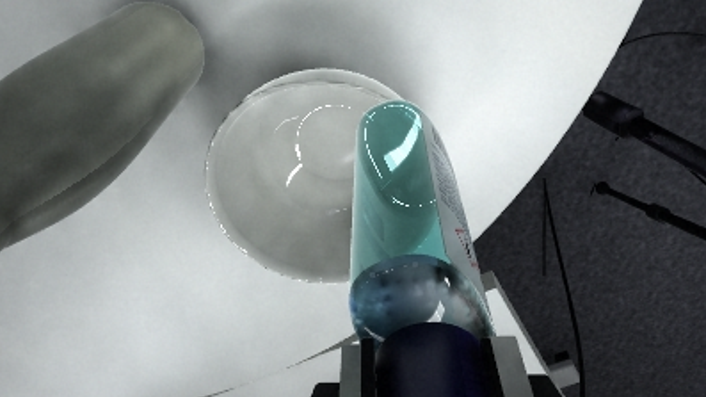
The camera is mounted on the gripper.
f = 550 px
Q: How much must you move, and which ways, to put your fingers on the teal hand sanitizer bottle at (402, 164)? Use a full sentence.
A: Measured from the fingertips in the gripper frame, the teal hand sanitizer bottle at (402, 164) lies 0.4 cm to the left, 2.4 cm up and 4.5 cm forward.
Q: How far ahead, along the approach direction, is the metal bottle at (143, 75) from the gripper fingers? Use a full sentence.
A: Looking down the gripper's axis, the fingertips are behind the metal bottle at (143, 75) by 19.5 cm.
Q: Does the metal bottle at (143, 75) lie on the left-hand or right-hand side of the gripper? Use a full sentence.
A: From the hand's current position, the metal bottle at (143, 75) is to the left.
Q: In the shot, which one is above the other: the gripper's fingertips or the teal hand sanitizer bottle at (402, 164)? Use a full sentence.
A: The teal hand sanitizer bottle at (402, 164) appears above the gripper's fingertips in the shot.
